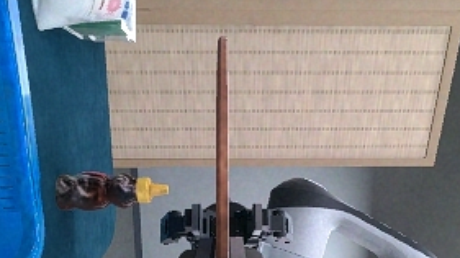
real length of the brown sauce bottle at pixel (x=123, y=195): 4.6 inches
object width the brown sauce bottle at pixel (x=123, y=195): 2.2 inches
measured depth of the brown sauce bottle at pixel (x=123, y=195): 23.0 inches
